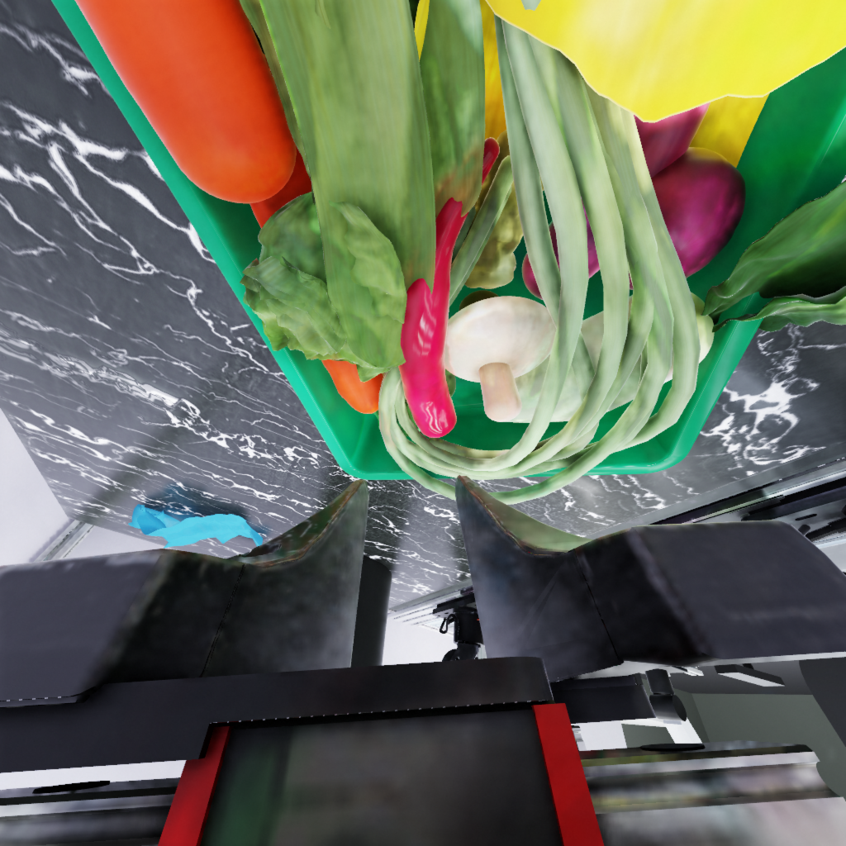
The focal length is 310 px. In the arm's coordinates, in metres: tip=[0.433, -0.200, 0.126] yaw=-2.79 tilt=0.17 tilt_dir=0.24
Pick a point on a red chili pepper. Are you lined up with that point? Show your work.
Red chili pepper: at (417, 372)
Going straight down, the gripper lands at: (427, 396)
Error right in the image ≈ -0.005 m
Error up in the image ≈ 0.022 m
Image right, in the arm's axes = (cos(yaw), sin(yaw)) = (cos(-2.79), sin(-2.79)) = (-0.939, -0.344)
Image up, in the arm's axes = (-sin(yaw), cos(yaw)) = (0.344, -0.939)
Move = error right × image right + error up × image up = -0.005 × (-0.939, -0.344) + 0.022 × (0.344, -0.939) = (0.012, -0.019) m
Target = tip + move = (0.433, -0.200) + (0.012, -0.019) = (0.445, -0.219) m
Distance to move = √(0.012² + (-0.019)²) = 0.022 m
Lined up (within 0.02 m)? 0.022 ≥ 0.02, so no
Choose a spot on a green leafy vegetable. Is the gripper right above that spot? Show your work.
Green leafy vegetable: at (388, 100)
Going straight down, the gripper lands at: (427, 396)
Error right in the image ≈ -0.010 m
Error up in the image ≈ 0.123 m
Image right, in the arm's axes = (cos(yaw), sin(yaw)) = (cos(-2.79), sin(-2.79)) = (-0.939, -0.344)
Image up, in the arm's axes = (-sin(yaw), cos(yaw)) = (0.344, -0.939)
Move = error right × image right + error up × image up = -0.010 × (-0.939, -0.344) + 0.123 × (0.344, -0.939) = (0.052, -0.112) m
Target = tip + move = (0.433, -0.200) + (0.052, -0.112) = (0.485, -0.312) m
Distance to move = √(0.052² + (-0.112)²) = 0.123 m
Lined up (within 0.02 m)? 0.123 ≥ 0.02, so no
